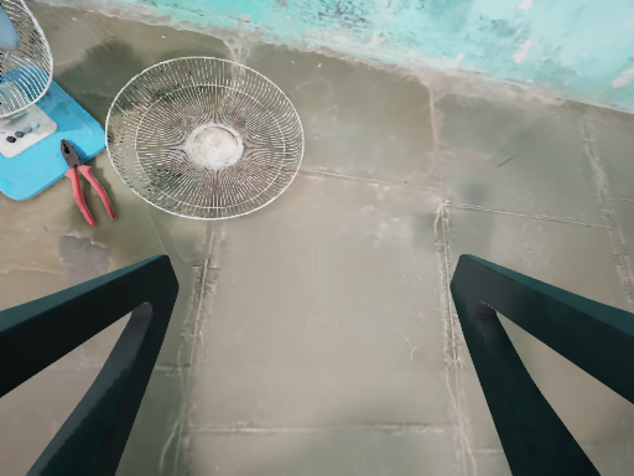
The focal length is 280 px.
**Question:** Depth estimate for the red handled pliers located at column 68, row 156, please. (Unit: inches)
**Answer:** ~23in

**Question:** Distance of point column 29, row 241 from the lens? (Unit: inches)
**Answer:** ~22in

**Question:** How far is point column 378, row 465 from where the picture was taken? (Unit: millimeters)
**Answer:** ~569mm

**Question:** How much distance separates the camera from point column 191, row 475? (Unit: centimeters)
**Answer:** ~51cm

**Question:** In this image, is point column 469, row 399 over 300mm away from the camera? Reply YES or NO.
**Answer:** YES

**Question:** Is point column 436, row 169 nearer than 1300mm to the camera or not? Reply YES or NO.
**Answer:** YES

